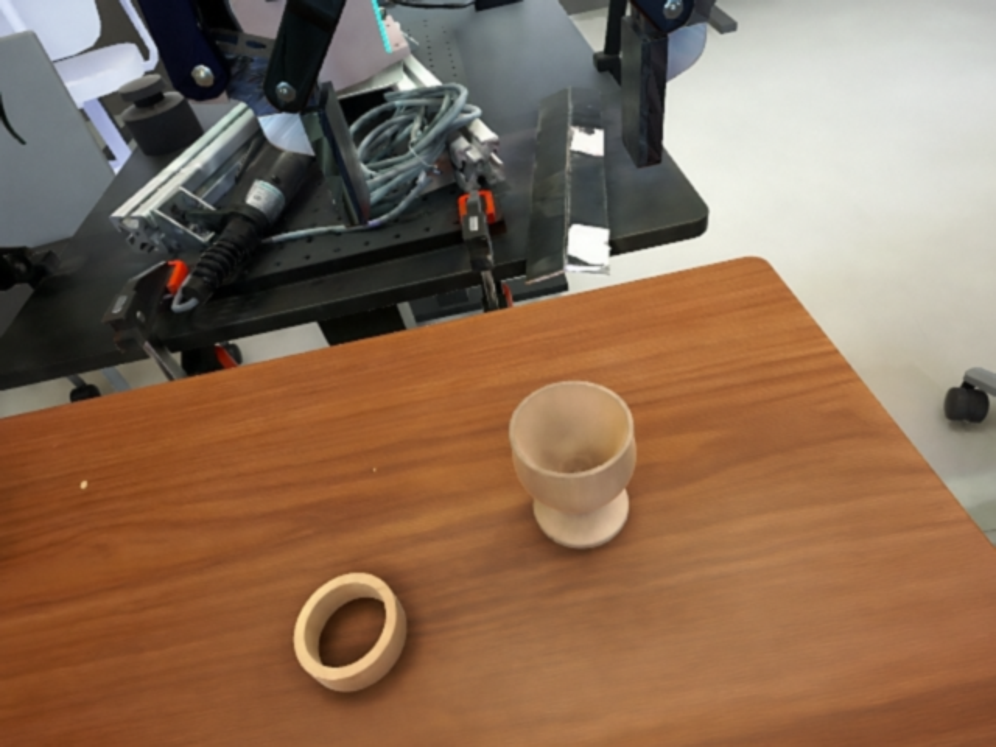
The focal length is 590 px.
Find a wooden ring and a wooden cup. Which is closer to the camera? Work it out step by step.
Wooden ring: pixel (318, 607), depth ≈ 23.8 cm
Wooden cup: pixel (578, 481), depth ≈ 20.7 cm
Depths: 20.7 < 23.8
Closer: wooden cup
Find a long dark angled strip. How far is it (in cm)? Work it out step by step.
Position in the image: (578, 182)
Edge pixels: (532, 185), (605, 185)
Size in the image = 605 − 532 = 73 px
Real size ≈ 6.2 cm
Distance from the camera = focal length × real size ÷ size in the image = 590 × 6.2 ÷ 73 = 50.1 cm
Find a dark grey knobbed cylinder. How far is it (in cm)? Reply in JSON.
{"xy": [171, 129], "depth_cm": 72.3}
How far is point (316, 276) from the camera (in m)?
0.487
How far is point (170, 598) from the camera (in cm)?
26.7
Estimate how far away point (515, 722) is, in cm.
20.8
